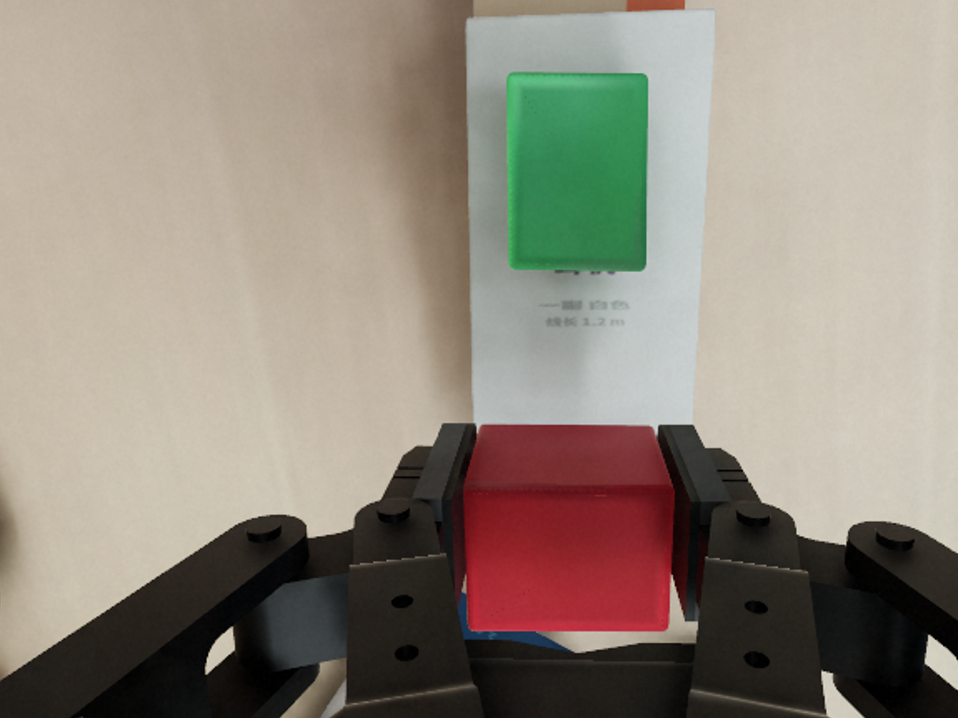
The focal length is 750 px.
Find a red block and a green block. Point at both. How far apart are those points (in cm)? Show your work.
Red block: at (562, 493), depth ~ 13.5 cm
Green block: at (552, 220), depth ~ 15.1 cm
Gap in the image plane ~ 5.2 cm
Depth gap = 15.1 - 13.5 = 1.6 cm
Total distance = sqrt(gap in the image plane**2 + depth gap**2) = sqrt(5.2**2 + 1.6**2) = 5.4 cm
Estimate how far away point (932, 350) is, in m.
0.312
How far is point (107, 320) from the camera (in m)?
0.322
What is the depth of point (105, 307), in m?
0.321
